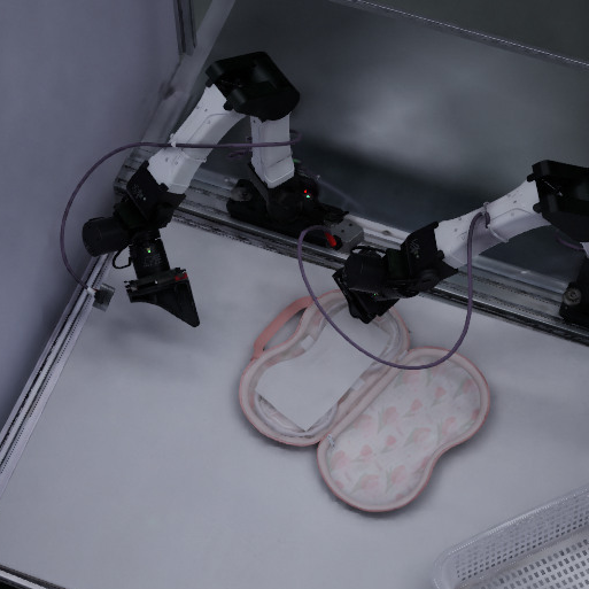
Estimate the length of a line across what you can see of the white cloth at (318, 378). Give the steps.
True span ≈ 10.3 cm
Edge pixels: (297, 357), (339, 399)
Apparent span = √((339 - 297)² + (399 - 357)²) = 59 px
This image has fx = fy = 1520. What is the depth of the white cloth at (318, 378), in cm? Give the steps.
Depth = focal length × true span / apparent span = 1520 × 10.3 / 59 = 265.4 cm
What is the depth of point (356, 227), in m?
2.460
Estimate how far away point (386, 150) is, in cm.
276.1
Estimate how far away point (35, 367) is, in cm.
263.8
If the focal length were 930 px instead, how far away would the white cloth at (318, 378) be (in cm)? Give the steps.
Depth = focal length × true span / apparent span = 930 × 10.3 / 59 = 162.4 cm
